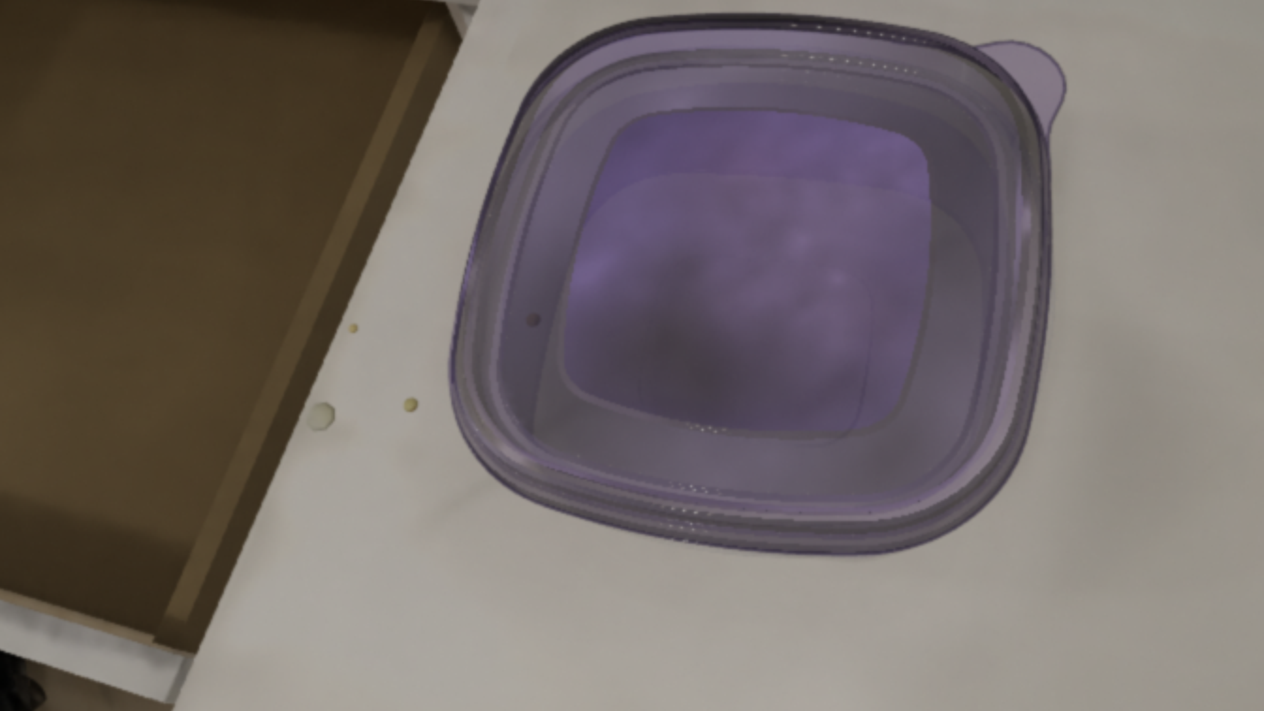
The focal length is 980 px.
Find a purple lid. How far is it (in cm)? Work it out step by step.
Position in the image: (670, 249)
Opposite edges: (472, 241), (1047, 318)
Span in the image = sqrt((1047 - 472)^2 + (318 - 241)^2) = 580 px
Actual span ≈ 16.3 cm
Distance = focal length * actual span / span in the image = 980 * 16.3 / 580 = 27.5 cm
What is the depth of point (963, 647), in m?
0.302
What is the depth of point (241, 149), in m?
0.673
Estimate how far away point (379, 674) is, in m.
0.325
